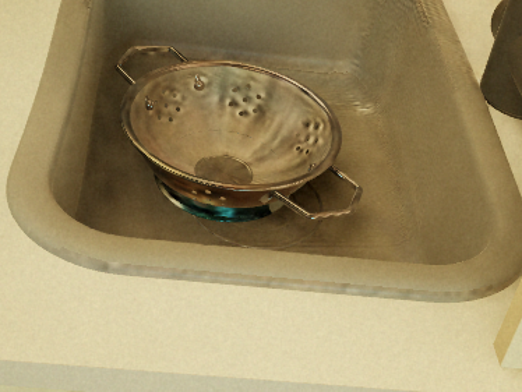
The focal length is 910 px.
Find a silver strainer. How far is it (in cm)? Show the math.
Pixel: (221, 175)
Opposite edges: (120, 117), (334, 164)
Size in pixels = sqrt((334 - 120)^2 + (164 - 117)^2) = 219 px
Physical size: about 9.5 cm
Depth = focal length * physical size / size in pixels = 910 * 9.5 / 219 = 39.5 cm
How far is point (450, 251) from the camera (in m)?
0.357
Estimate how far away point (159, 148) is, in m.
0.421
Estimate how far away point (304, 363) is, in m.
0.255
